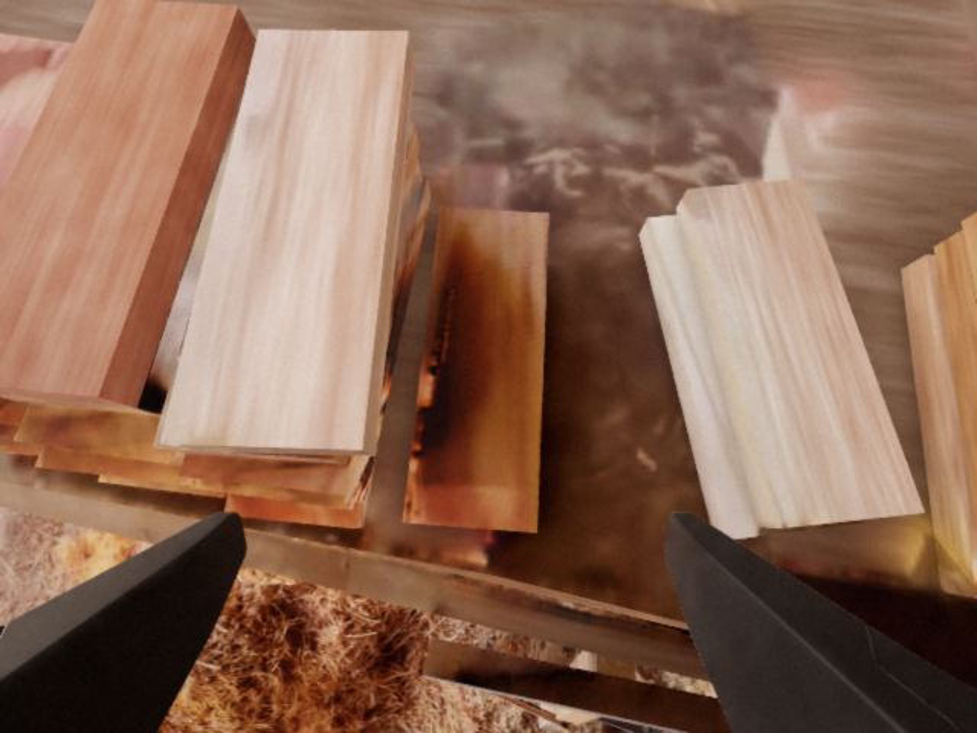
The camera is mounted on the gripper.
**Question:** How long do you think the orange-brown plank @ x=483, y=439 is (centimeters)? Answer in JSON.
**Answer:** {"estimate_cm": 19.6}

**Question:** Tell me if the orange-brown plank @ x=483, y=439 would slide into a 11 cm opening without touching the sides. Answer in JSON.
**Answer:** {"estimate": true}

